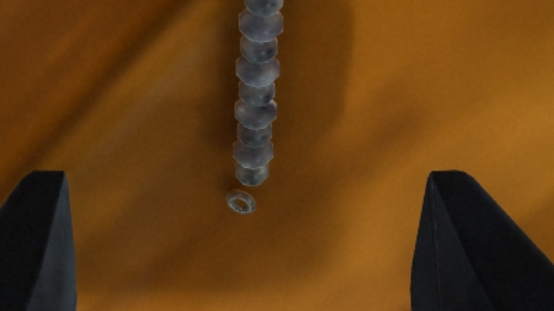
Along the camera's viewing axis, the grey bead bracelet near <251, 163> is 12.1 cm out.
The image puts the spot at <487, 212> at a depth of 9.2 cm.
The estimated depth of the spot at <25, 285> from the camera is 8.0 cm.
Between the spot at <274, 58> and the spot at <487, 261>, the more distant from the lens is the spot at <274, 58>.
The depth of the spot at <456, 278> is 9.0 cm.
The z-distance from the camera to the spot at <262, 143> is 12.0 cm.
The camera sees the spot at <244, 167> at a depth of 12.2 cm.
